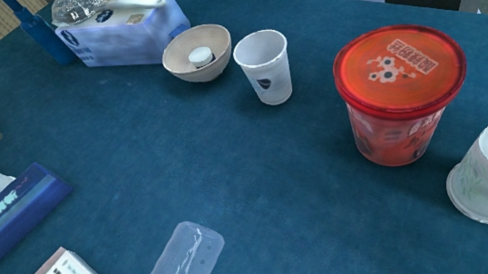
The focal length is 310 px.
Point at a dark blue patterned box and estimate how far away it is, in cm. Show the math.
Pixel: (27, 190)
Endpoints: (2, 190), (36, 225)
Apparent size = sqrt((36 - 2)**2 + (225 - 190)**2) = 49 px
Physical size ~ 6.6 cm
Depth = focal length * physical size / apparent size = 310 * 6.6 / 49 = 41.8 cm
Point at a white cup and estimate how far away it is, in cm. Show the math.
Pixel: (274, 83)
Endpoints: (250, 34), (290, 95)
Apparent size = sqrt((290 - 250)**2 + (95 - 34)**2) = 73 px
Physical size ~ 10.2 cm
Depth = focal length * physical size / apparent size = 310 * 10.2 / 73 = 43.3 cm
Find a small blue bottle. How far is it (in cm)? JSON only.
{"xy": [63, 55], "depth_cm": 65.2}
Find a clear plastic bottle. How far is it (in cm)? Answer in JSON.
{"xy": [188, 260], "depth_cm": 30.5}
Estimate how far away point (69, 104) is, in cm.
58.5
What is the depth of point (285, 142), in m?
0.42
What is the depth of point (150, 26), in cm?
52.6
